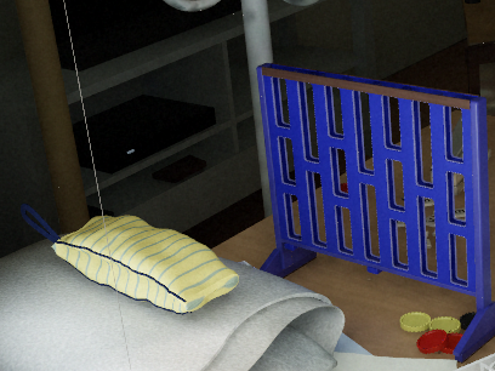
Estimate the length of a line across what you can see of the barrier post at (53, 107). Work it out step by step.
True size ≈ 6.2 cm
Edge pixels: (37, 111), (67, 105)
Apparent size = √((67 - 37)² + (111 - 105)²) = 31 px
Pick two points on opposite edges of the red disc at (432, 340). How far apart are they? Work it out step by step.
True size ≈ 3.0 cm
Edge pixels: (417, 346), (447, 336)
Apparent size = √((447 - 417)² + (346 - 336)²) = 32 px
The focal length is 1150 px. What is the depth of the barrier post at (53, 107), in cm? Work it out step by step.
Distance from the camera = focal length × true size / apparent size = 1150 × 6.2 / 31 = 230.0 cm
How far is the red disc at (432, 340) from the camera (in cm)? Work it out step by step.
Distance from the camera = focal length × true size / apparent size = 1150 × 3.0 / 32 = 107.8 cm
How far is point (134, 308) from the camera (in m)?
1.04
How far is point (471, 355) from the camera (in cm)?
108.1
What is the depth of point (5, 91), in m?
2.62
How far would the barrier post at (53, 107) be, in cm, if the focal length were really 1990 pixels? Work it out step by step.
Distance from the camera = focal length × true size / apparent size = 1990 × 6.2 / 31 = 398.0 cm
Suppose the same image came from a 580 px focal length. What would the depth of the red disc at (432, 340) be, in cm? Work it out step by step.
Distance from the camera = focal length × true size / apparent size = 580 × 3.0 / 32 = 54.4 cm
